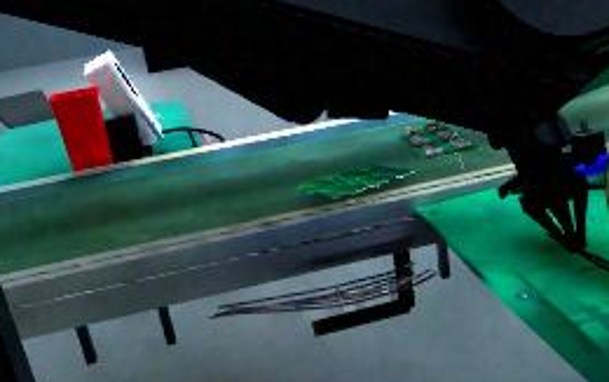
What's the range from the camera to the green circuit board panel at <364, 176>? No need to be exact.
About 111 cm.

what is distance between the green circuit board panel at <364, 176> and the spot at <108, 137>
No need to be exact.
About 62 cm.

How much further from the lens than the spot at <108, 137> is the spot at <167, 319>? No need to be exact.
About 68 cm.

